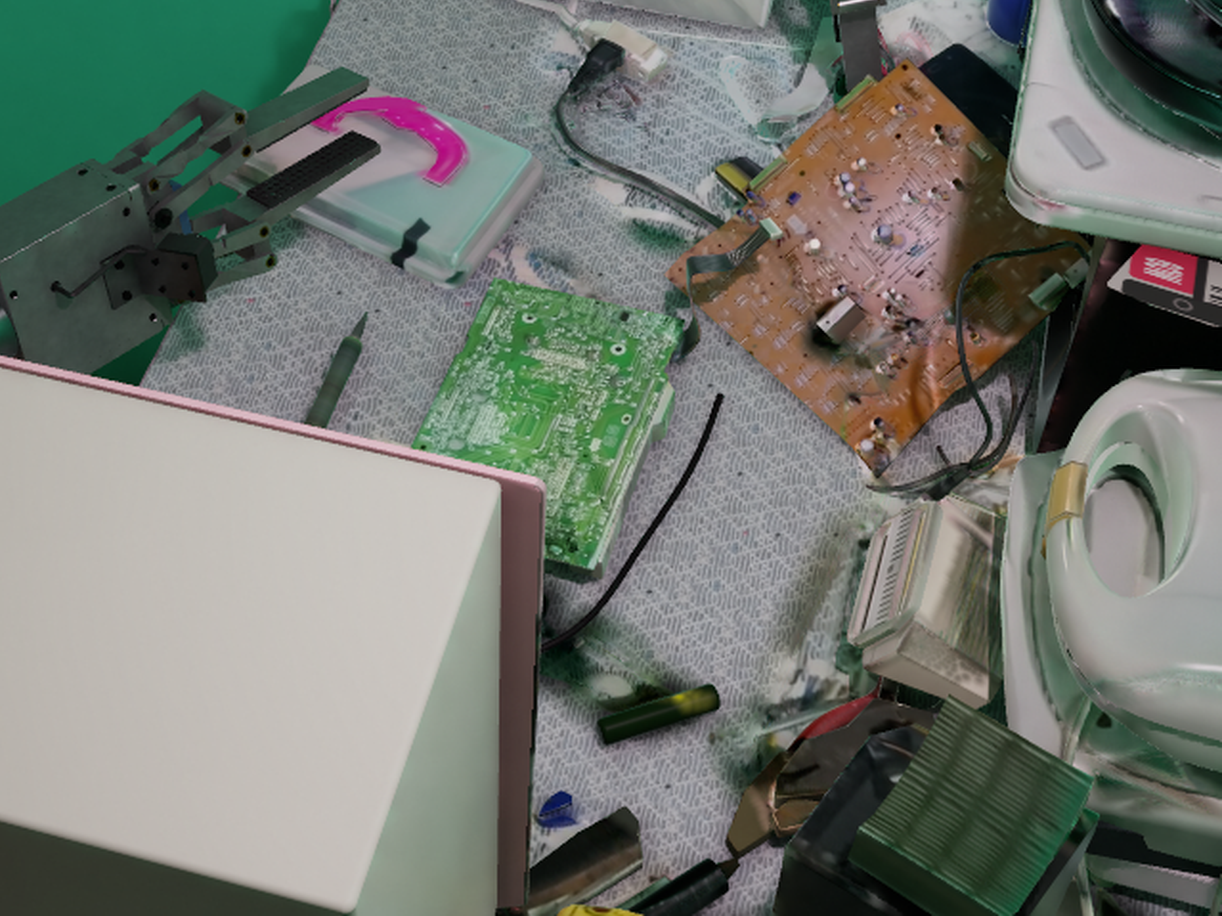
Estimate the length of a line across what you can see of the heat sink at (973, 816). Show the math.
Real size ≈ 8.0 cm
Edge pixels: (915, 904), (1026, 738)
Size in the image = √((1026 - 915)² + (904 - 738)²) = 200 px
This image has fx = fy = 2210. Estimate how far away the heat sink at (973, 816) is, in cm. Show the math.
Distance from the camera = focal length × real size / size in the image = 2210 × 8.0 / 200 = 88.4 cm
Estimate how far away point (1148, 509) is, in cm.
106.1
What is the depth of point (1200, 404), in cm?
102.1
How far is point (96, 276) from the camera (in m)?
1.015
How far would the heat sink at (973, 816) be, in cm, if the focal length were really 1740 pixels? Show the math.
Distance from the camera = focal length × real size / size in the image = 1740 × 8.0 / 200 = 69.6 cm
